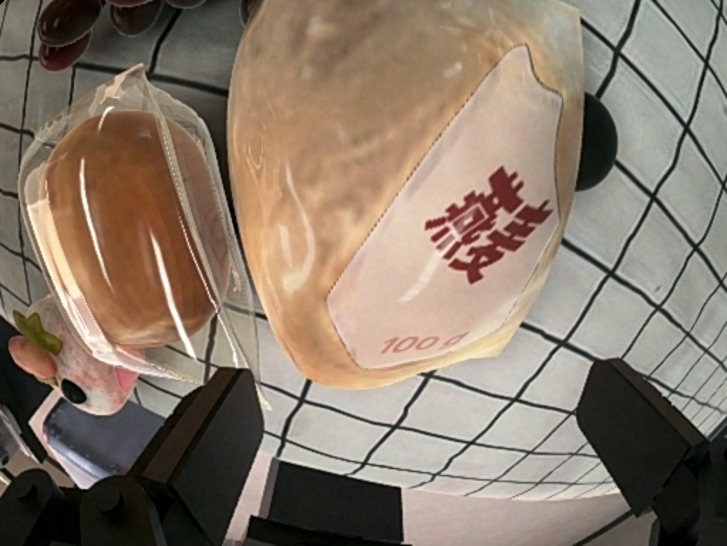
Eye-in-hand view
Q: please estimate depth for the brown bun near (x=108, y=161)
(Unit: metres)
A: 0.054m
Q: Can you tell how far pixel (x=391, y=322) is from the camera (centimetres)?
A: 7.1cm
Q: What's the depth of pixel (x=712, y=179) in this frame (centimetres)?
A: 8.4cm
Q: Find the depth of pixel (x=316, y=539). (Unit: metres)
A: 0.234m
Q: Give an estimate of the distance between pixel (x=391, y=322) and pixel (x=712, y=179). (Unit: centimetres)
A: 16.7cm
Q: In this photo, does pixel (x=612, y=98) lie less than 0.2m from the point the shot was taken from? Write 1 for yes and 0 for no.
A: 1
